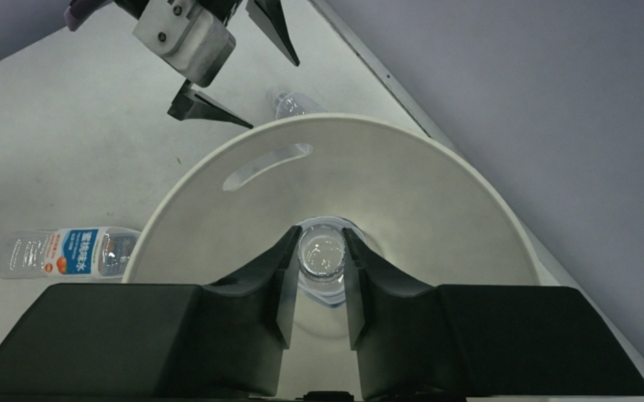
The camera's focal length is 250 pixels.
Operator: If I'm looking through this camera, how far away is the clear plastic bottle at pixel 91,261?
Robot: about 30.5cm
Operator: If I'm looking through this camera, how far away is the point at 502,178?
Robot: about 35.6cm
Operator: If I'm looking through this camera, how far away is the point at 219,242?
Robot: about 18.4cm
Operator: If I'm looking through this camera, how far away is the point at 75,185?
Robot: about 40.4cm
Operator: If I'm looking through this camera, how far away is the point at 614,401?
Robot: about 29.3cm
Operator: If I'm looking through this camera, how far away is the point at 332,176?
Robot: about 20.5cm
